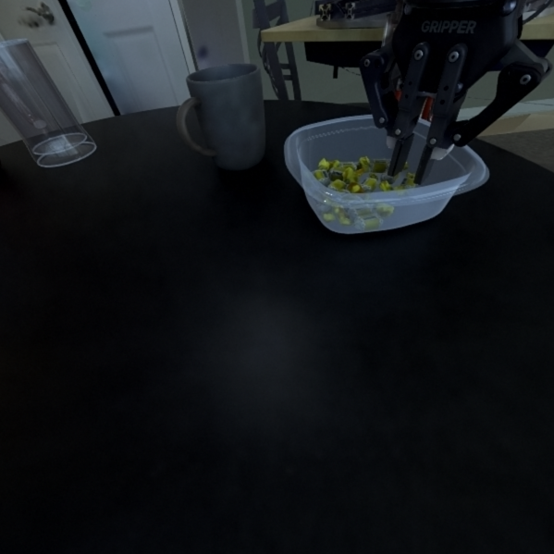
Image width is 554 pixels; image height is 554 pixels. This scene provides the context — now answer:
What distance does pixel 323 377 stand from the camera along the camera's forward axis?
16.9cm

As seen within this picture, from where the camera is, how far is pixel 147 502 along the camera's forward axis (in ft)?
0.444

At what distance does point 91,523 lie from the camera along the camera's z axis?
0.434 feet

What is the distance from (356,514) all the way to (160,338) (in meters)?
0.163

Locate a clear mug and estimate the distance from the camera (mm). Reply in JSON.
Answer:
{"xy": [56, 138], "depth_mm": 418}

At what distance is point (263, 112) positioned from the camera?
334 millimetres

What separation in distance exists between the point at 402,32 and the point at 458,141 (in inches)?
3.64

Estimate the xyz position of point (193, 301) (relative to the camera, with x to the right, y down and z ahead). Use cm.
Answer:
(-7.0, 2.1, 22.1)

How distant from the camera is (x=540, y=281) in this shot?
202 mm

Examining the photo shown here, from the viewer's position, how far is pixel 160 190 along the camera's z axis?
0.356 meters

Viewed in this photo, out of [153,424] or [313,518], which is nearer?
[313,518]

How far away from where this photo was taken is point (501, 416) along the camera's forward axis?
146 millimetres

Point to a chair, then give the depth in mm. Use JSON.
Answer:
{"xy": [262, 12], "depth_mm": 862}

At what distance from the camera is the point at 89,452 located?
153mm

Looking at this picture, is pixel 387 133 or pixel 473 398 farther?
pixel 387 133

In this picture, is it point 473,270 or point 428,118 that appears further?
point 428,118

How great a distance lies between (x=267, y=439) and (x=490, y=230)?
264 mm

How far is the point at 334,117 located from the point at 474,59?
323 millimetres

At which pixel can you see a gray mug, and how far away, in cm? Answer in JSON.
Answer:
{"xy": [237, 148], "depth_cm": 33.6}

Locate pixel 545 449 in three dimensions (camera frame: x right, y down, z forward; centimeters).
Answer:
(13.9, 8.9, 13.4)
